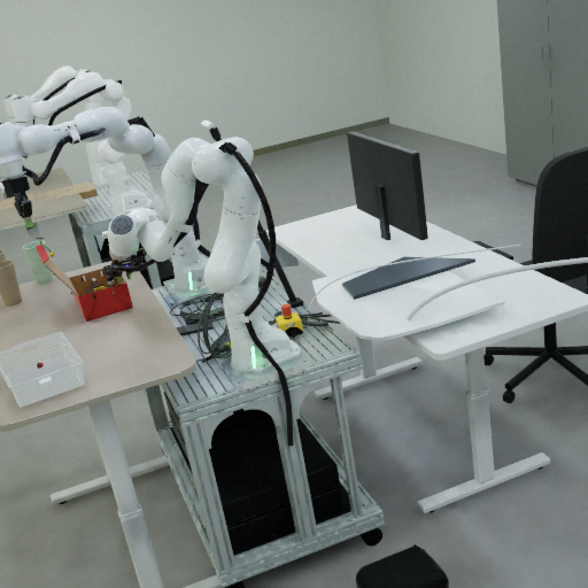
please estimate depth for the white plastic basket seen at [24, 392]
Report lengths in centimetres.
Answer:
232 cm
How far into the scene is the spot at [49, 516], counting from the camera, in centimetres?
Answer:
343 cm
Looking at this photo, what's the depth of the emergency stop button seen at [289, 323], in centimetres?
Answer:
281 cm
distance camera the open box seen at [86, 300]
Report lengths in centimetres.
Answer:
282 cm
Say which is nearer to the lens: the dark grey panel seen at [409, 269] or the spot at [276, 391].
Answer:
the spot at [276, 391]
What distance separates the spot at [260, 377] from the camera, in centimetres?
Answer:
255 cm
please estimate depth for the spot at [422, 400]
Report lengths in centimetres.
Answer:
380 cm
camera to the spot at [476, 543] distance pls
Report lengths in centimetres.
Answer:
287 cm
